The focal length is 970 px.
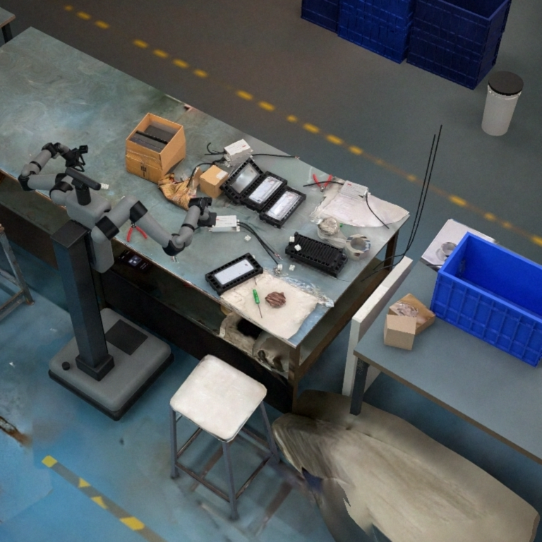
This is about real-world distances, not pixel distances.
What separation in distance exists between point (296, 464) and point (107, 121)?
2106 mm

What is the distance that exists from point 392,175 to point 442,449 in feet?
7.047

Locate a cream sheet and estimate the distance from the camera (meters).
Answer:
(297, 308), 4.484 meters

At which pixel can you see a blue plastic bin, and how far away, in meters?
(488, 294), 4.179 meters

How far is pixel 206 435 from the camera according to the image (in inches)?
197.09

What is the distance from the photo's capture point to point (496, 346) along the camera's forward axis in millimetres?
4361

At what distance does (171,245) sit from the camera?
4.244m

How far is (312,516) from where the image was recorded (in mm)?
4729

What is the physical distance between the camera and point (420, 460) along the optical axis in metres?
4.596

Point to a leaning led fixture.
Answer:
[245,181]

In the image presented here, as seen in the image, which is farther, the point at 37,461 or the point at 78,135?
the point at 78,135

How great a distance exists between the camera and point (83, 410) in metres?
5.091

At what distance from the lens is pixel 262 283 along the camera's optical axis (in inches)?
179.97

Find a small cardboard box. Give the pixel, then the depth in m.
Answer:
[209, 178], 4.882 m

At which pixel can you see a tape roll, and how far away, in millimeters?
[355, 241], 4729 millimeters

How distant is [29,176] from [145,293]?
3.000ft

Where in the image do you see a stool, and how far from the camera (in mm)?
(209, 386), 4477 mm

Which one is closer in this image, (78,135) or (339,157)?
(78,135)

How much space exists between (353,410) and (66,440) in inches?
58.50

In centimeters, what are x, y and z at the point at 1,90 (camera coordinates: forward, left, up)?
(543.9, 152.0, 101.5)

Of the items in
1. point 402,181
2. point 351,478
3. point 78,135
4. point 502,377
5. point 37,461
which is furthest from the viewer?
point 402,181

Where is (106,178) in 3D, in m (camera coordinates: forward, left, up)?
(5.010, 0.851, 0.478)

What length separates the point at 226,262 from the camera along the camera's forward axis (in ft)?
15.295
